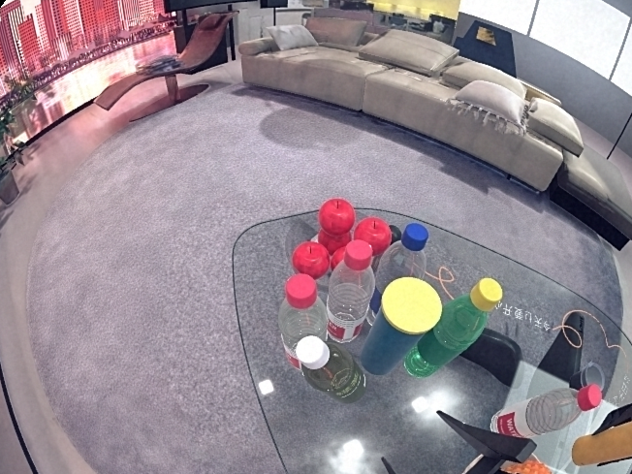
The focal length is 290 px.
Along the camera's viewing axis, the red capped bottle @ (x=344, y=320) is 39.1 cm out.
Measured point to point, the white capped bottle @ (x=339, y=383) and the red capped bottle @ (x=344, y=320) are 11.0 cm apart.
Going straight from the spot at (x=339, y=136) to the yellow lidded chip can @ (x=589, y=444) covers 178.0 cm.
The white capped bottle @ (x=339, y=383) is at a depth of 29.2 cm.
